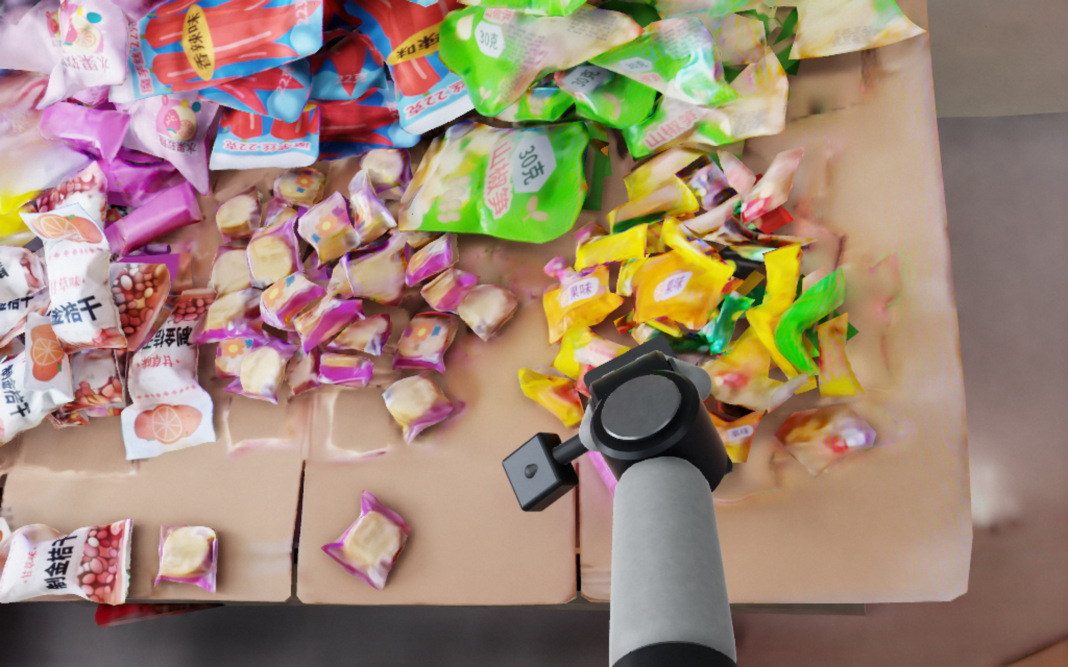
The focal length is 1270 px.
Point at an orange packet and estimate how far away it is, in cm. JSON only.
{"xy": [571, 298], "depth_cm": 100.6}
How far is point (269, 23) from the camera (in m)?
1.083
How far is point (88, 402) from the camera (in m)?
1.074
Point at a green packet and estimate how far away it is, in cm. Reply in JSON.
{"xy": [528, 191], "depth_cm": 102.7}
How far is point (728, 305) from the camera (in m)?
0.959
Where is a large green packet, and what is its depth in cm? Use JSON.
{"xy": [671, 71], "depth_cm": 102.3}
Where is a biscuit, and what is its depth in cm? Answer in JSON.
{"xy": [269, 376], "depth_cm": 101.7}
